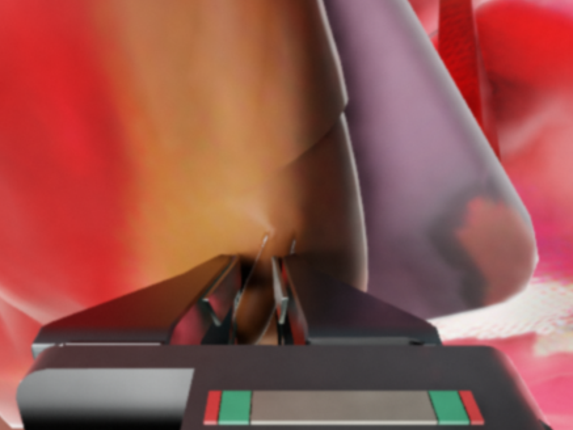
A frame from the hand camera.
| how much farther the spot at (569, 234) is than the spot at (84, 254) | 0.245 m. |
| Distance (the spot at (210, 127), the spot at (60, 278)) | 0.086 m. |
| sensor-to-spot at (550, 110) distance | 0.394 m. |
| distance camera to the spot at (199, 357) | 0.072 m. |
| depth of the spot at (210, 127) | 0.133 m. |
